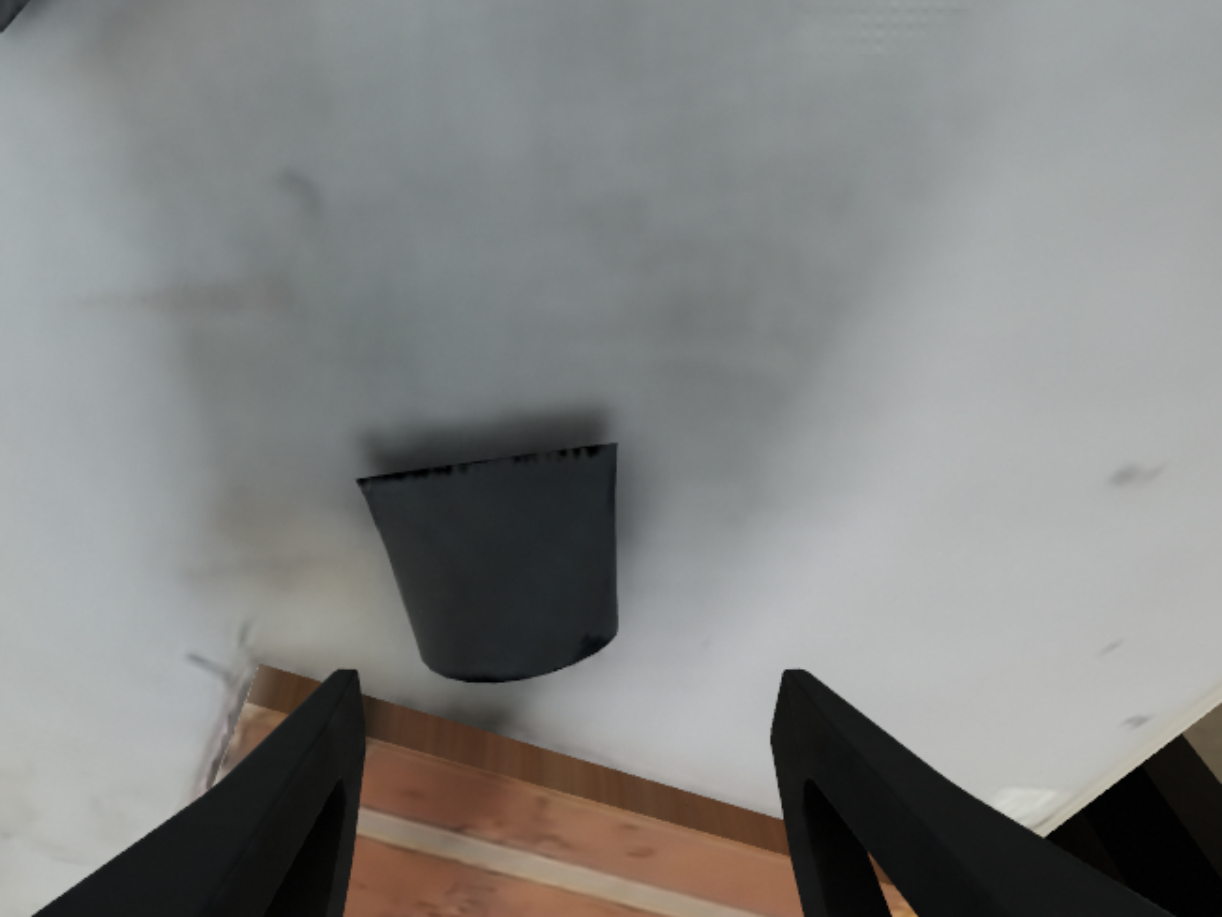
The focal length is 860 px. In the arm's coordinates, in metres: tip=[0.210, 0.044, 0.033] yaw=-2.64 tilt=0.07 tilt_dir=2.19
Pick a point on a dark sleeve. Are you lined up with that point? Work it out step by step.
Dark sleeve: at (450, 533)
Going straight down, the gripper lands at: (564, 621)
Offset right in the image ~ -0.019 m
Offset up in the image ~ 0.011 m
Image right, in the arm's axes = (cos(yaw), sin(yaw)) = (cos(-2.64), sin(-2.64)) = (-0.877, -0.481)
Image up, in the arm's axes = (-sin(yaw), cos(yaw)) = (0.481, -0.877)
Move = offset right * image right + offset up * image up = -0.019 * (-0.877, -0.481) + 0.011 * (0.481, -0.877) = (0.022, -0.001) m
New position = tip + move = (0.210, 0.044) + (0.022, -0.001) = (0.232, 0.043) m
Length of the move = sqrt(0.022**2 + (-0.001)**2) = 0.022 m
Lined up (within 0.02 m)? 0.022 >= 0.02, so no
